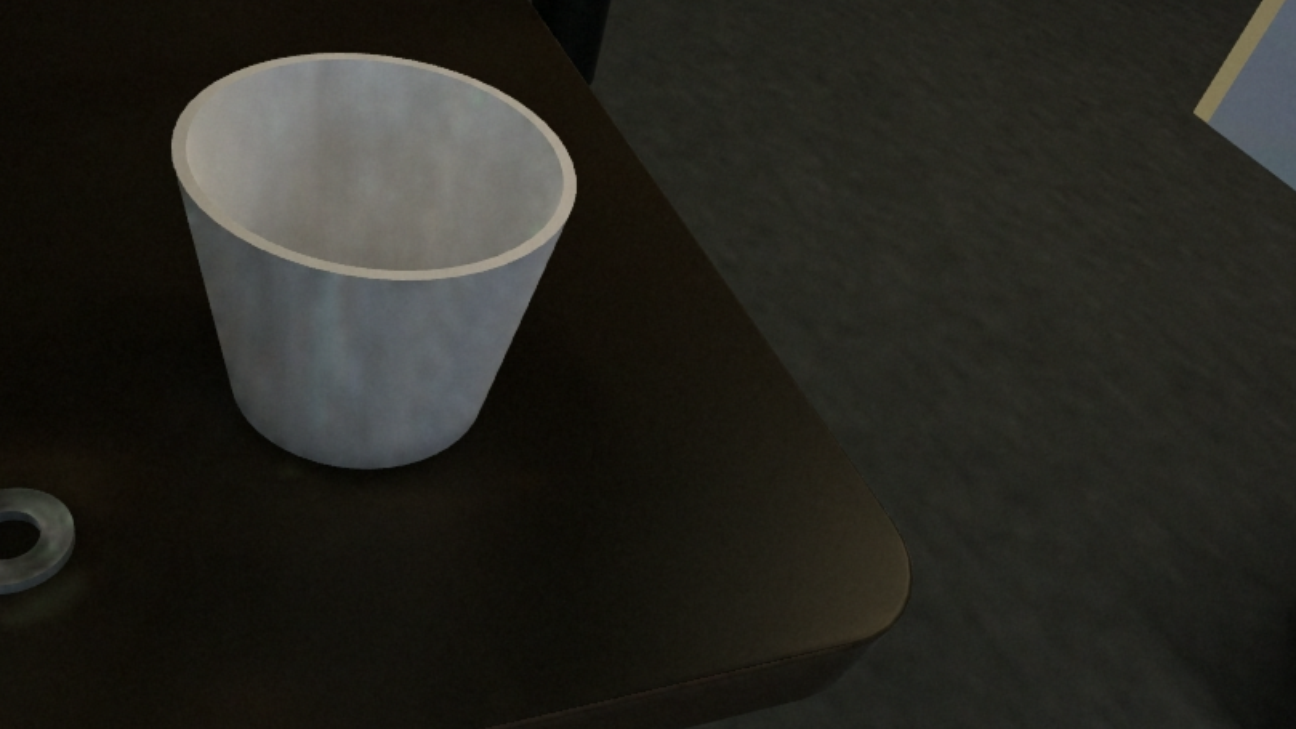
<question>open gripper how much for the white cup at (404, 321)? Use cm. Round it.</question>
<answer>6 centimetres</answer>
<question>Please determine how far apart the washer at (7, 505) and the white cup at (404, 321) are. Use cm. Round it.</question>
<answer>7 centimetres</answer>
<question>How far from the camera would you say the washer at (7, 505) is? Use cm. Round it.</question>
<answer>18 centimetres</answer>
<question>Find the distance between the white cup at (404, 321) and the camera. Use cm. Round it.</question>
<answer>17 centimetres</answer>
